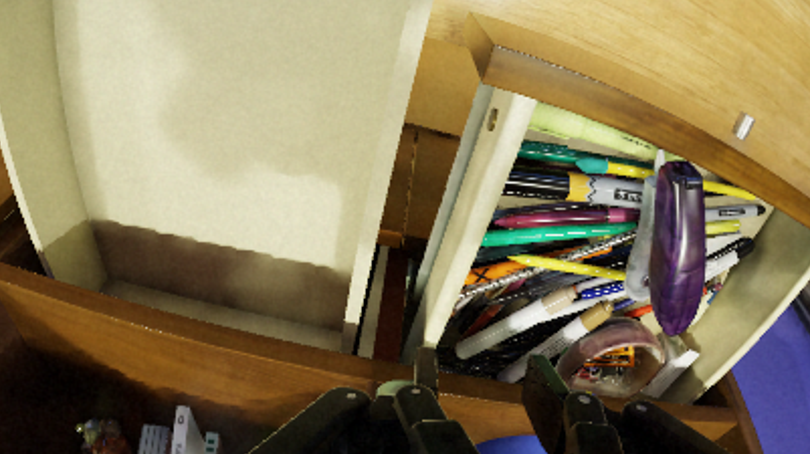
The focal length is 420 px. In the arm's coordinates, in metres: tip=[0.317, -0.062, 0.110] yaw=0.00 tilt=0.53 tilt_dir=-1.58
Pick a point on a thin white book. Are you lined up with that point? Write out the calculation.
Thin white book: at (184, 430)
Going straight down, the gripper lands at: (468, 235)
Offset right in the picture ~ -0.202 m
Offset up in the picture ~ -0.158 m
Picture right, in the arm's axes = (cos(yaw), sin(yaw)) = (cos(0.00), sin(0.00)) = (1.000, 0.000)
Picture up, in the arm's axes = (-sin(yaw), cos(yaw)) = (0.000, 1.000)
Move = offset right * picture right + offset up * picture up = -0.202 * (1.000, 0.000) + (-0.158) * (0.000, 1.000) = (-0.202, -0.158) m
New position = tip + move = (0.317, -0.062) + (-0.202, -0.158) = (0.115, -0.220) m
Length of the move = sqrt((-0.202)**2 + (-0.158)**2) = 0.256 m
Lined up (within 0.02 m)? 0.256 >= 0.02, so no
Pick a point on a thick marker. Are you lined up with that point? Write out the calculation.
Thick marker: at (546, 188)
Going straight down, the gripper lands at: (468, 235)
Offset right in the picture ~ 0.053 m
Offset up in the picture ~ 0.013 m
Picture right, in the arm's axes = (cos(yaw), sin(yaw)) = (cos(0.00), sin(0.00)) = (1.000, 0.000)
Picture up, in the arm's axes = (-sin(yaw), cos(yaw)) = (0.000, 1.000)
Move = offset right * picture right + offset up * picture up = 0.053 * (1.000, 0.000) + 0.013 * (0.000, 1.000) = (0.053, 0.013) m
New position = tip + move = (0.317, -0.062) + (0.053, 0.013) = (0.370, -0.049) m
Length of the move = sqrt(0.053**2 + 0.013**2) = 0.055 m
Lined up (within 0.02 m)? 0.055 >= 0.02, so no
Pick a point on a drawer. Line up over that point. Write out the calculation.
Drawer: at (196, 202)
Going straight down, the gripper lands at: (468, 235)
Offset right in the picture ~ -0.214 m
Offset up in the picture ~ -0.038 m (measured parallel to the ground, though from here the point appears above the landing spot)
Picture right, in the arm's axes = (cos(yaw), sin(yaw)) = (cos(0.00), sin(0.00)) = (1.000, 0.000)
Picture up, in the arm's axes = (-sin(yaw), cos(yaw)) = (0.000, 1.000)
Move = offset right * picture right + offset up * picture up = -0.214 * (1.000, 0.000) + (-0.038) * (0.000, 1.000) = (-0.214, -0.038) m
New position = tip + move = (0.317, -0.062) + (-0.214, -0.038) = (0.103, -0.100) m
Length of the move = sqrt((-0.214)**2 + (-0.038)**2) = 0.217 m
Already lined up (within 0.02 m)? 0.217 >= 0.02, so no
